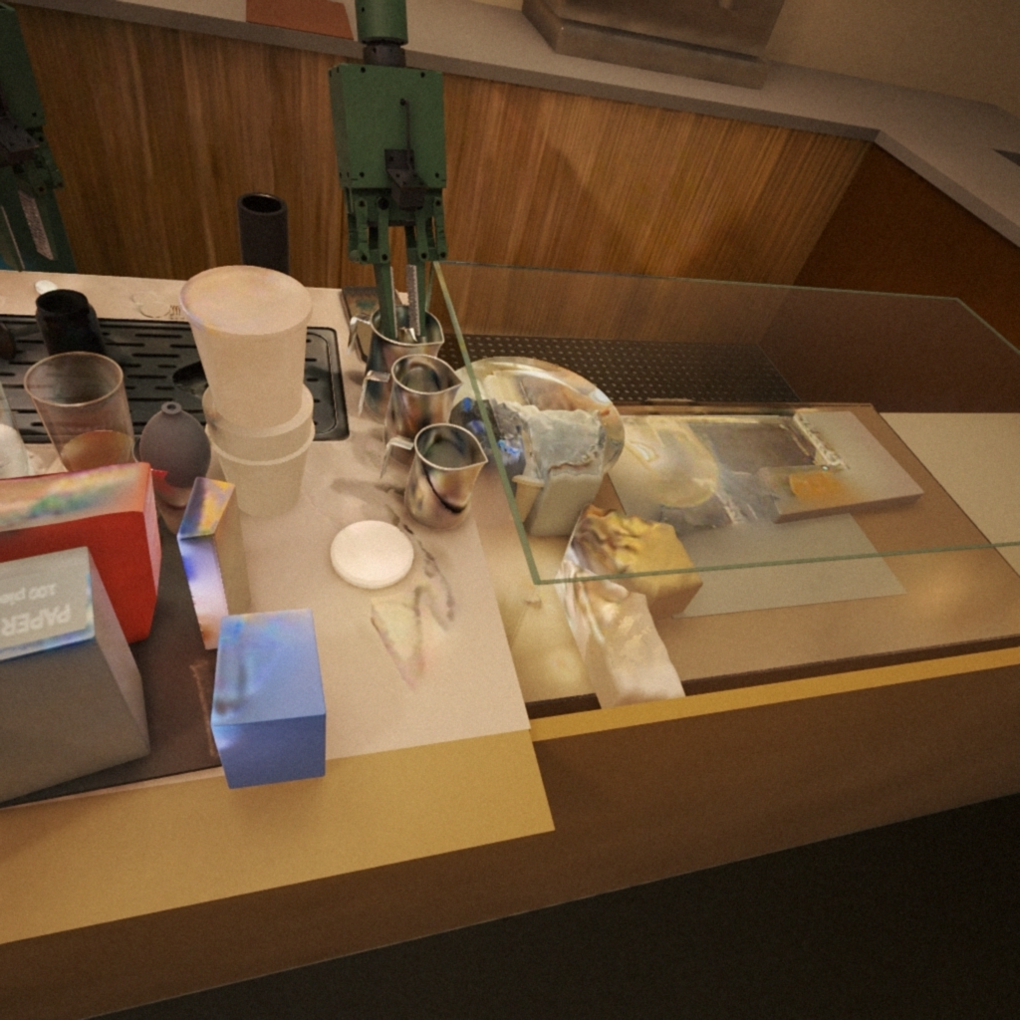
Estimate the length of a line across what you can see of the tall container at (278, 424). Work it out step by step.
True span: about 20.8 cm
Opposite edges: (245, 266), (249, 513)
Span in pixels = sqrt((249 - 245)^2 + (513 - 266)^2) = 247 px
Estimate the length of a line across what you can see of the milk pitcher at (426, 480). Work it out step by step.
True span: about 9.4 cm
Opposite edges: (412, 518), (448, 424)
Span in pixels = sqrt((448 - 412)^2 + (518 - 424)^2) = 101 px
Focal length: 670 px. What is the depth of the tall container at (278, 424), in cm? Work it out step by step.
Distance = focal length * true span / span in pixels = 670 * 20.8 / 247 = 56.4 cm
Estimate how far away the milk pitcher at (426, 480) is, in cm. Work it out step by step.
Distance = focal length * true span / span in pixels = 670 * 9.4 / 101 = 62.4 cm
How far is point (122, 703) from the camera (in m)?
0.389
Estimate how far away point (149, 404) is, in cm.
66.2
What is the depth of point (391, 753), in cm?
48.5
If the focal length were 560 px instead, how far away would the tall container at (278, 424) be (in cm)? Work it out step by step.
Distance = focal length * true span / span in pixels = 560 * 20.8 / 247 = 47.2 cm
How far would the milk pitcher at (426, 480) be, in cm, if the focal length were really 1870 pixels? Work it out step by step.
Distance = focal length * true span / span in pixels = 1870 * 9.4 / 101 = 174.0 cm
